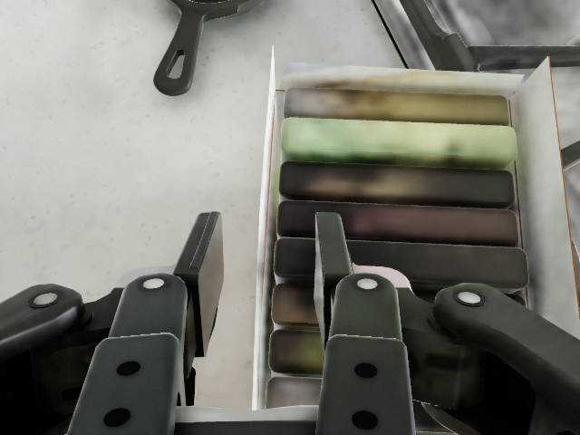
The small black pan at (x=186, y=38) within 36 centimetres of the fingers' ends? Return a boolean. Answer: true
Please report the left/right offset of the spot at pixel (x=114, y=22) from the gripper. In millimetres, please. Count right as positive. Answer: -106
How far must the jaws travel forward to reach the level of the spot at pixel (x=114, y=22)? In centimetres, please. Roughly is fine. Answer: 22
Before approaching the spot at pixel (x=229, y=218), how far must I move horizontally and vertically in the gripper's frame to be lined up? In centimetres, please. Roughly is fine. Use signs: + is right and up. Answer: -3, -5
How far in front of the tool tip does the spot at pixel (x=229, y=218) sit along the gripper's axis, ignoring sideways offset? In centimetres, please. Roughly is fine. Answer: 13
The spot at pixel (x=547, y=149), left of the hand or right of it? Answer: right
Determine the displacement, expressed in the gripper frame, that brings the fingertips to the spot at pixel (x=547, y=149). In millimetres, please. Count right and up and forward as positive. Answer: 87, 20, 25
